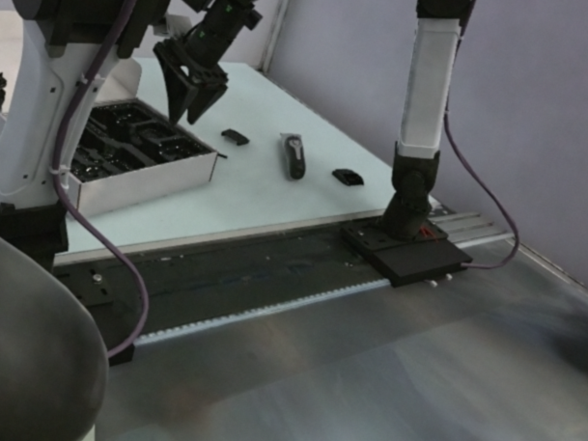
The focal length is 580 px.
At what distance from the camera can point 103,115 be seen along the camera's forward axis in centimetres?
96.2

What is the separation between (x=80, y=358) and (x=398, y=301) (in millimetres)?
755

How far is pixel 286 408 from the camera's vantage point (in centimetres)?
61.6

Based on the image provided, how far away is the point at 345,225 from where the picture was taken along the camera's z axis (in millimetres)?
938

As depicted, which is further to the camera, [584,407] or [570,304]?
[570,304]

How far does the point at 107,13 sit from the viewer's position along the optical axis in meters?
0.365

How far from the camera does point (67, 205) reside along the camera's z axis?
0.506 meters

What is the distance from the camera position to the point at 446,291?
92.2cm

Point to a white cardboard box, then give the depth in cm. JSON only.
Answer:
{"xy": [119, 186], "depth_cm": 79.1}

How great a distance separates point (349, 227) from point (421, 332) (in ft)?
0.671

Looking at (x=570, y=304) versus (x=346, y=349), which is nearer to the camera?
(x=346, y=349)

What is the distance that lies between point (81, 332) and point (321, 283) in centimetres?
69.8

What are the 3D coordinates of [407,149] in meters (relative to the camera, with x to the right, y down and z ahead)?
(0.161, -0.103, 0.884)

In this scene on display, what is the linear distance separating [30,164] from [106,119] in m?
0.535

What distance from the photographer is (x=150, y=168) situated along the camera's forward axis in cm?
82.3

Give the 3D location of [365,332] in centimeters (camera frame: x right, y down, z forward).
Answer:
(8.9, 14.5, 77.1)

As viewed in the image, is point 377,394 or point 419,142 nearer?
point 377,394

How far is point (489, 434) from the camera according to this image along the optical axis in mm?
693
